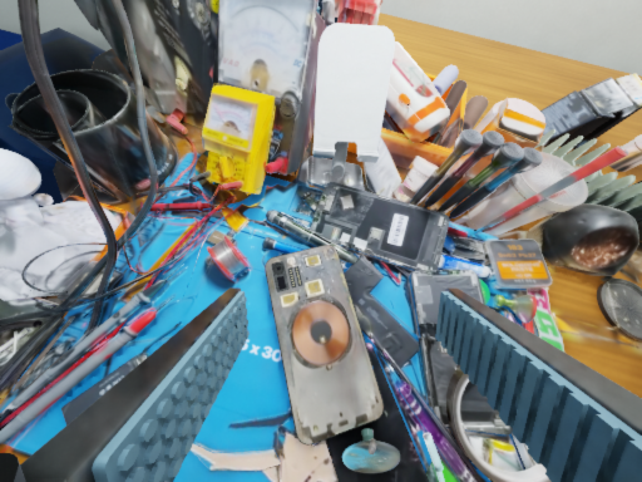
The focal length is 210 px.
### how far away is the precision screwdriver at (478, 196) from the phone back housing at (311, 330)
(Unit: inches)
7.8 inches.

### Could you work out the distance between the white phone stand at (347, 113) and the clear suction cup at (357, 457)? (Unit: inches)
10.4 inches.

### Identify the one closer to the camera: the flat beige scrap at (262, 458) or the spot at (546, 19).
The flat beige scrap at (262, 458).

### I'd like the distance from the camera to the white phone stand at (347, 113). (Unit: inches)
7.0 inches.

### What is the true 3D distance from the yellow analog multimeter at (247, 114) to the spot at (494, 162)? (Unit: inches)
8.1 inches.

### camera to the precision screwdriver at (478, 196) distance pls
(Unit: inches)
7.8 inches.

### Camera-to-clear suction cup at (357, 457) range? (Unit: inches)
6.0 inches.

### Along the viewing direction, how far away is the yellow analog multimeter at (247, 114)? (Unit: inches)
7.5 inches.

